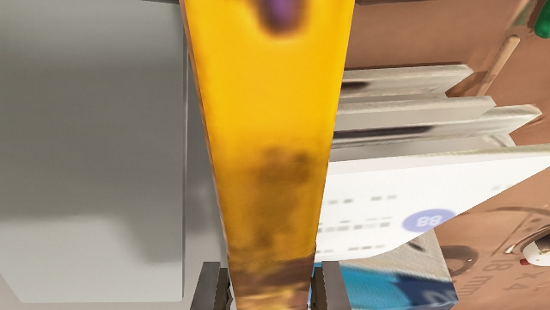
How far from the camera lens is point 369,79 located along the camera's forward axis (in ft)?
0.776

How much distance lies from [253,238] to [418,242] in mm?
276

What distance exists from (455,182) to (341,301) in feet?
0.444

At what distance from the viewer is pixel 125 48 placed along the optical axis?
0.091 m

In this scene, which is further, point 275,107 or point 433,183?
point 433,183

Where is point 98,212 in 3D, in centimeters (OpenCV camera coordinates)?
(-5.6, 1.8, 13.7)

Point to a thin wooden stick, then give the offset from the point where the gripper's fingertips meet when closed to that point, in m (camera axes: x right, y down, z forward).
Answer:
(490,77), offset (0.128, -0.081, 0.137)

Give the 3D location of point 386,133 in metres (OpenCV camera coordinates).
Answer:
(0.059, -0.011, 0.226)

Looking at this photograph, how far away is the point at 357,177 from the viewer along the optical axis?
0.672 feet

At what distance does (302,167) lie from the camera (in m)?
0.074

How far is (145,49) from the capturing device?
0.300 ft

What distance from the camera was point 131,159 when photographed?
0.118 meters

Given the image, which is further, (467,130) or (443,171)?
(467,130)

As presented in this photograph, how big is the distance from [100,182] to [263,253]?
58mm

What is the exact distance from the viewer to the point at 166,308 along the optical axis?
23.5 centimetres

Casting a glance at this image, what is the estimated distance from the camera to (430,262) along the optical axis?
0.325 m
